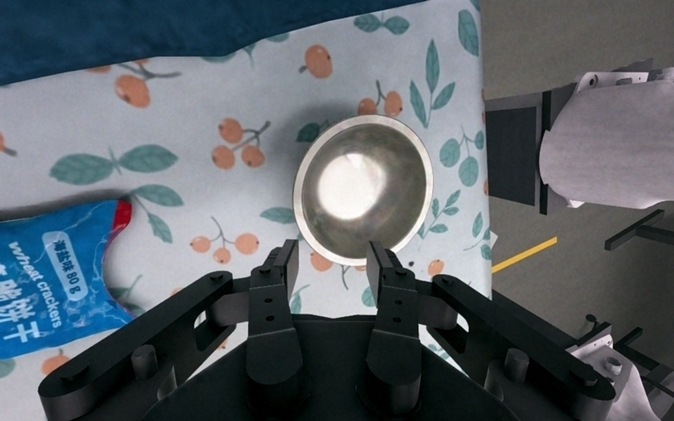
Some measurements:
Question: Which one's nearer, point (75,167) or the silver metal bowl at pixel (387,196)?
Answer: Point (75,167)

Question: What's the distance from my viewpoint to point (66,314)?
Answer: 194 millimeters

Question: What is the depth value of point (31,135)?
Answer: 181 millimeters

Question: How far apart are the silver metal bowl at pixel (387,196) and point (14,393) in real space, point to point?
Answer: 369 millimeters

